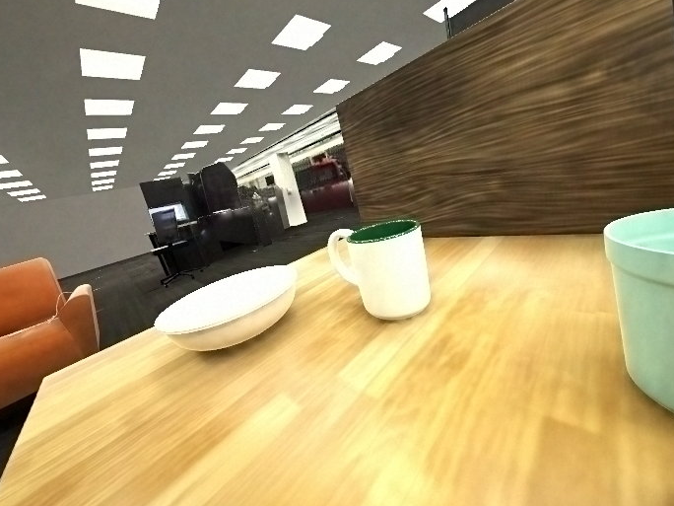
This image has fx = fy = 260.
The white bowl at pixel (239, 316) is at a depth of 236 mm.
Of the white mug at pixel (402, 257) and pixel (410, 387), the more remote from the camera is the white mug at pixel (402, 257).
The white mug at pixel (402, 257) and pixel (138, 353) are 340 mm apart.
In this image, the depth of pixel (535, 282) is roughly 249 mm.
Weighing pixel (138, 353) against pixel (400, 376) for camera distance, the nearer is pixel (400, 376).
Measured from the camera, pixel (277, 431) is 166 mm away.
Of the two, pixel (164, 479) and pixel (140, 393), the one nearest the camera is pixel (164, 479).
